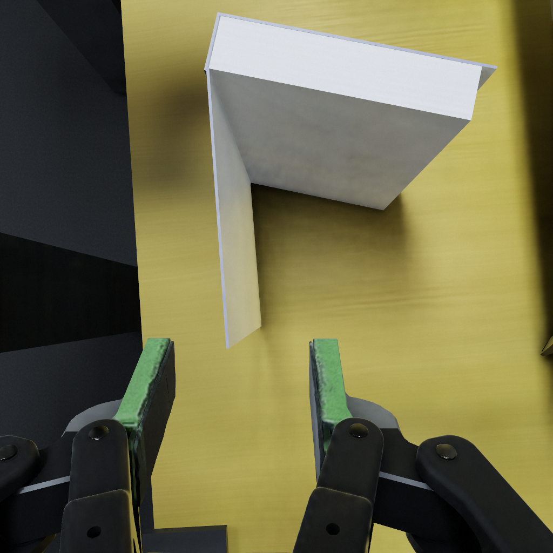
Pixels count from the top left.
Question: how far the open book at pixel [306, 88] from gripper fingers
(in inches)
Answer: 6.9

Question: how far the spot at pixel [385, 115] from gripper fingers
(in inches)
Answer: 7.4

Question: how far the spot at pixel [228, 530] from gripper fingers
(in inches)
Answer: 16.8

Question: how far the spot at pixel [414, 436] from gripper fingers
(in inches)
Answer: 16.1

